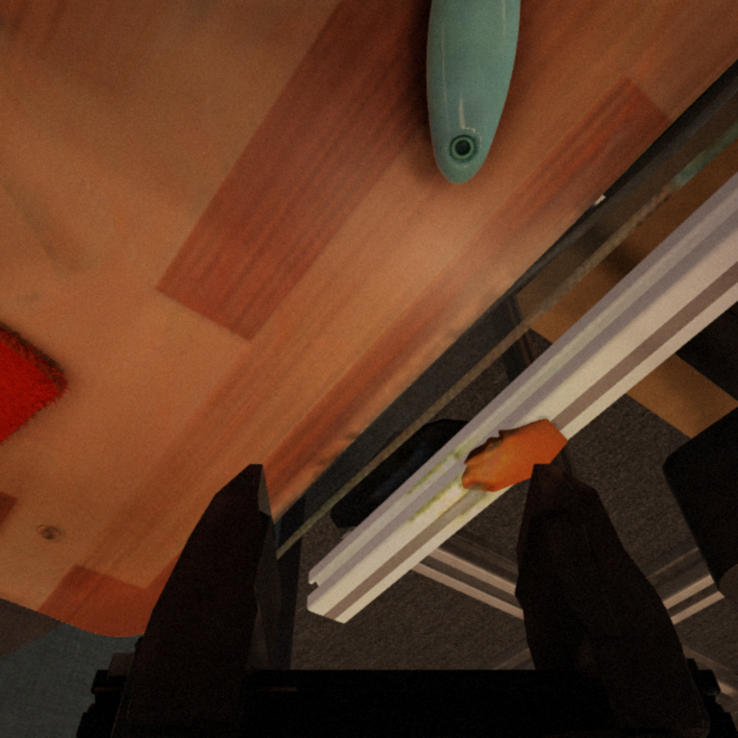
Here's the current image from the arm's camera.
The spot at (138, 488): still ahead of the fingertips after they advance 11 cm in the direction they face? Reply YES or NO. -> NO
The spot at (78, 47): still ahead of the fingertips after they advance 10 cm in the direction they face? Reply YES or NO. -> NO
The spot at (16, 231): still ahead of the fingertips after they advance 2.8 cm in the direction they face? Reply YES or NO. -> YES
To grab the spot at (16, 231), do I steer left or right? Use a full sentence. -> To line up with the spot at (16, 231), the gripper must shift left.
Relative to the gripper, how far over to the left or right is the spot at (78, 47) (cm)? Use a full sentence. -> The arm's lateral step to align the jaws with the spot at (78, 47) is 6.8 cm to the left.
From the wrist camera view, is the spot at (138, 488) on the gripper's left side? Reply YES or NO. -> YES
